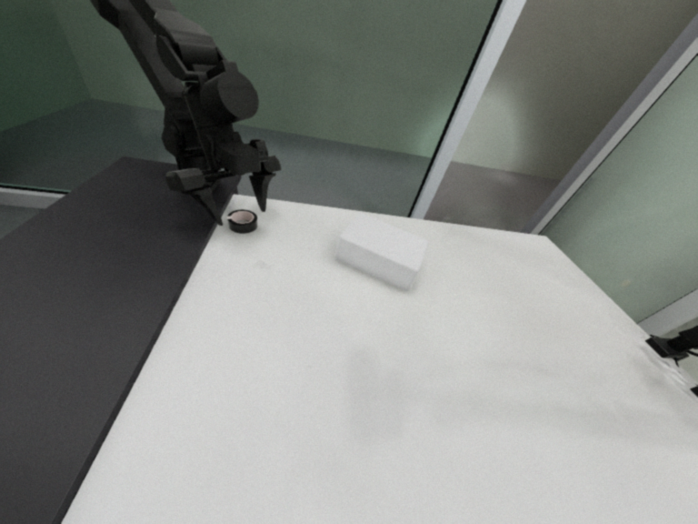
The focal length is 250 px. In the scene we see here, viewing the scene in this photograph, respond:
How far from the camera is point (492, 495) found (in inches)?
10.50

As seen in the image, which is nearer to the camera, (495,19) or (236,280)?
(236,280)

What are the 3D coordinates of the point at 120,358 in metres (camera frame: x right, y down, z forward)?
(-0.256, 0.108, 0.282)

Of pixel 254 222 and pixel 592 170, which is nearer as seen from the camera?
pixel 254 222

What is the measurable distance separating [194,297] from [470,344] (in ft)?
1.408

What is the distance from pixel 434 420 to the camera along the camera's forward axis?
0.309m

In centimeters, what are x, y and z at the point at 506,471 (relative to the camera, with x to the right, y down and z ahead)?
(17.8, 23.7, 28.5)

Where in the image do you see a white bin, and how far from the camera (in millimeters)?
(395, 265), 435 millimeters

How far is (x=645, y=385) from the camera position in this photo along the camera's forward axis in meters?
0.413

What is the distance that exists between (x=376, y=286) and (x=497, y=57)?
1.343 m

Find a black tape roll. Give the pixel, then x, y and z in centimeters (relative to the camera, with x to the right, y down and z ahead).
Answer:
(240,229), at (-20.6, -6.1, 47.8)

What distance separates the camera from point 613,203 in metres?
1.393

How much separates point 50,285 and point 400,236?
520 millimetres

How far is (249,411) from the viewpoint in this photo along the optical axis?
0.278 meters

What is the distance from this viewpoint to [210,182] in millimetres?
538

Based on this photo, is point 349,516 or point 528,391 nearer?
point 349,516

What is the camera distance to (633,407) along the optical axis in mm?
379

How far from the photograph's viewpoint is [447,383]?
1.141ft

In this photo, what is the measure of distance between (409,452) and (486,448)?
3.87 inches
